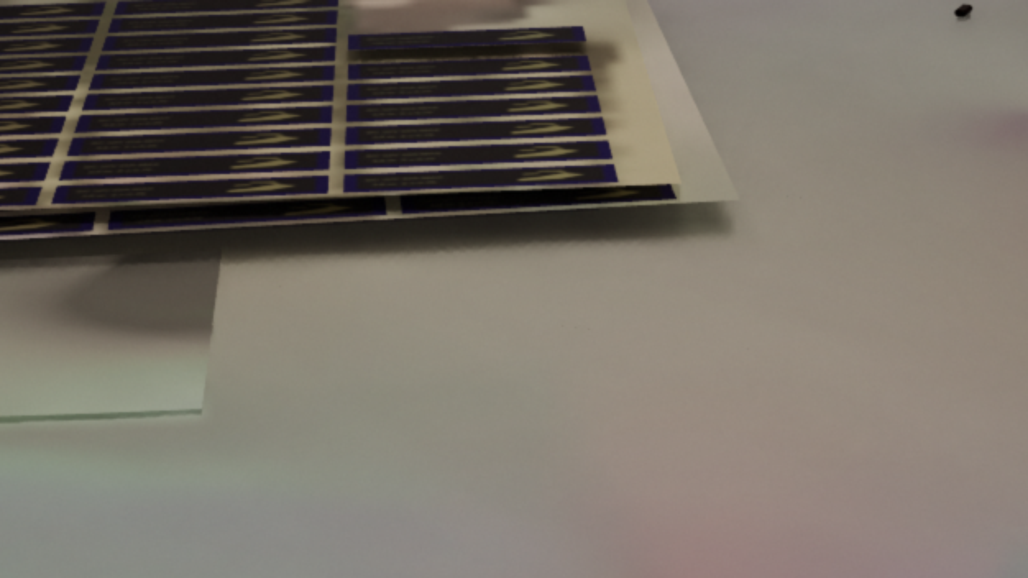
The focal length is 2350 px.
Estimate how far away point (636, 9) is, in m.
0.543
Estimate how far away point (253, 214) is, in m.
0.438
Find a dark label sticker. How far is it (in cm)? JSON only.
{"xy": [565, 33], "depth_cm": 51.0}
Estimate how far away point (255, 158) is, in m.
0.454
